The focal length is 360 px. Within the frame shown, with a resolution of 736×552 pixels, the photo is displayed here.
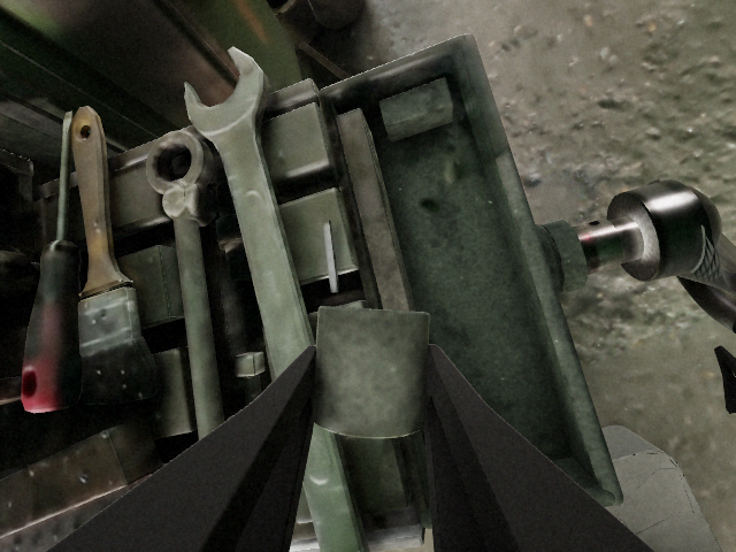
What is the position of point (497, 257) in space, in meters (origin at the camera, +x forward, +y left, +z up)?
(0.210, -0.075, 0.011)

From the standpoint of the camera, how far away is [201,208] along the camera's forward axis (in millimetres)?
207

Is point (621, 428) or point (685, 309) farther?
point (685, 309)

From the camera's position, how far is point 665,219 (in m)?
0.204

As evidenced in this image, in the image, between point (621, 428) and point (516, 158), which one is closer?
point (621, 428)

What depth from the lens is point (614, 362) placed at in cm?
103.1

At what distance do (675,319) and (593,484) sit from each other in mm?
1140

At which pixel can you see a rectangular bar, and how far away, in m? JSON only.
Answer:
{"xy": [396, 292], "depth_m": 0.190}

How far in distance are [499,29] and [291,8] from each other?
0.705 meters

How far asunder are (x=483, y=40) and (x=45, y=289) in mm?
1418

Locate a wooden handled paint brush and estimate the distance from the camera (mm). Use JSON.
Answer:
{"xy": [110, 349], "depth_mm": 198}

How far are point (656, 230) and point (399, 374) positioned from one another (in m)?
0.198

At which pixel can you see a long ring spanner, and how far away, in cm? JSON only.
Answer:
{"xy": [190, 201], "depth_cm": 20.2}

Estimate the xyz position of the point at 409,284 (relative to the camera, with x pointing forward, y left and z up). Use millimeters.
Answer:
(220, -26, -5)

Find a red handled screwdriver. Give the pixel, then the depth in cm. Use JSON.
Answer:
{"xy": [47, 350], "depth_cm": 19.4}

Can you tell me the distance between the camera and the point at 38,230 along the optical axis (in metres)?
0.234

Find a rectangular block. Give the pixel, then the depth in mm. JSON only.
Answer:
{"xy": [424, 109], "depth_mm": 208}

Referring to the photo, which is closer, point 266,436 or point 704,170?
point 266,436

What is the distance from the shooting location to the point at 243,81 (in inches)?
7.78

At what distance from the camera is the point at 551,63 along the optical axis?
3.811 feet

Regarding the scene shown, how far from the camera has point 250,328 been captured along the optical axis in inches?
8.94

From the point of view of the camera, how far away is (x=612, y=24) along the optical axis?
1132 millimetres

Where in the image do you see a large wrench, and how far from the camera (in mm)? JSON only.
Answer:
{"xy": [267, 242], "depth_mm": 184}
